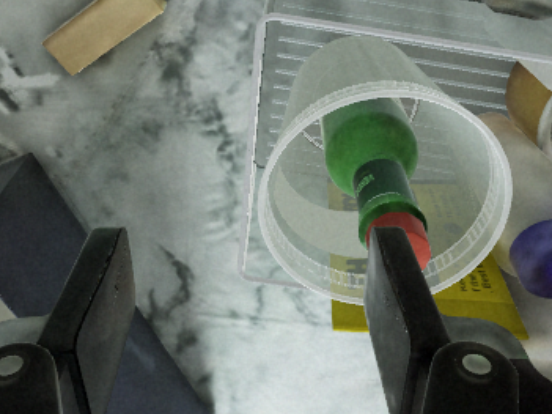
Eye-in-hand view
the wooden block at (x=125, y=0) z-depth (cm) = 34
range to pixel (x=151, y=68) (cm) = 38
more distant of pixel (x=165, y=173) / pixel (x=425, y=364) = pixel (x=165, y=173)
depth at pixel (x=230, y=314) (cm) = 49
additional distance pixel (x=228, y=249) beyond pixel (x=532, y=230) (cm) = 17
